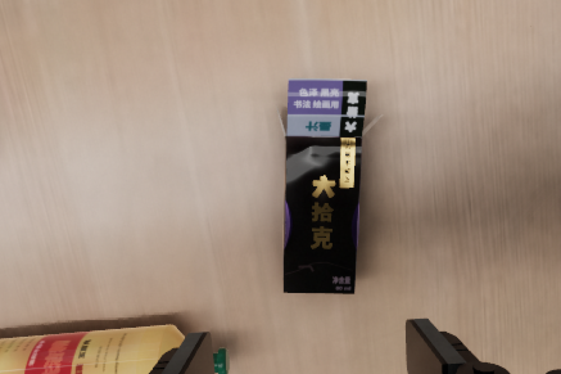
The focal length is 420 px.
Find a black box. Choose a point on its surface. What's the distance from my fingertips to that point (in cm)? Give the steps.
Where the fingertips would meet: pixel (309, 351), depth ≈ 15.0 cm
Black box: pixel (313, 207), depth ≈ 28.4 cm
Ahead = object depth - fingertip depth = 28.4 - 15.0 = 13.4 cm
Right of the fingertips ≈ 0.6 cm
Down from the fingertips ≈ -5.8 cm
Distance = √(ahead² + right² + down²) = √(13.4² + 0.6² + (-5.8)²) = 14.6 cm
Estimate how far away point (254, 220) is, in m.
0.319
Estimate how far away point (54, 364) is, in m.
0.282
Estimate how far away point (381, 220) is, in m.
0.320
